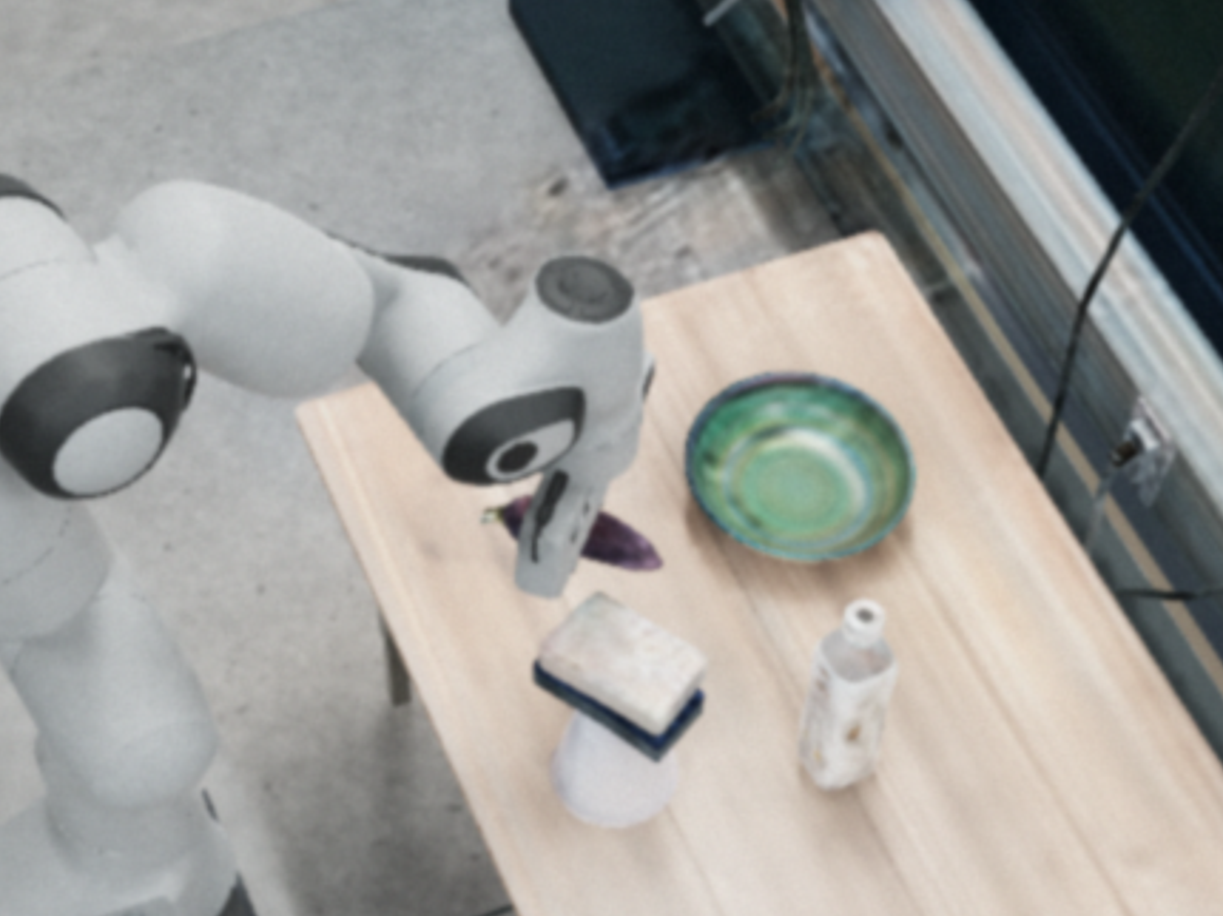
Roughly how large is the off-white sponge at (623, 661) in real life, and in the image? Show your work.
True size ≈ 11.8 cm
Edge pixels: (560, 623), (688, 700)
Size in the image = √((688 - 560)² + (700 - 623)²) = 149 px
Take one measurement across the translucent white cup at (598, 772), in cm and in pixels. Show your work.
True size ≈ 10.5 cm
Edge pixels: (552, 752), (668, 803)
Size in the image = √((668 - 552)² + (803 - 752)²) = 127 px
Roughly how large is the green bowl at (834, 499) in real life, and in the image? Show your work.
True size ≈ 20.6 cm
Edge pixels: (698, 415), (902, 517)
Size in the image = √((902 - 698)² + (517 - 415)²) = 228 px
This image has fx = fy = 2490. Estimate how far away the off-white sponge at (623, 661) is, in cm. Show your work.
Depth = focal length × true size / size in the image = 2490 × 11.8 / 149 = 197.2 cm
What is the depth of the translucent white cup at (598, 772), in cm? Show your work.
Depth = focal length × true size / size in the image = 2490 × 10.5 / 127 = 205.9 cm
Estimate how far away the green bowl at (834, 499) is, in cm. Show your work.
Depth = focal length × true size / size in the image = 2490 × 20.6 / 228 = 225.0 cm
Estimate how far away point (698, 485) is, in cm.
220.0
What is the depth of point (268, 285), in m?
1.468
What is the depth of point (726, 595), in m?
2.183
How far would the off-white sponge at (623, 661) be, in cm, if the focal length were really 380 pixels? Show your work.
Depth = focal length × true size / size in the image = 380 × 11.8 / 149 = 30.1 cm
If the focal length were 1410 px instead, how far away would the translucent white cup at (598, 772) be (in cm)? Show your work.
Depth = focal length × true size / size in the image = 1410 × 10.5 / 127 = 116.6 cm
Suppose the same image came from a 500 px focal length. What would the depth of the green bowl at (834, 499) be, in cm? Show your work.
Depth = focal length × true size / size in the image = 500 × 20.6 / 228 = 45.2 cm
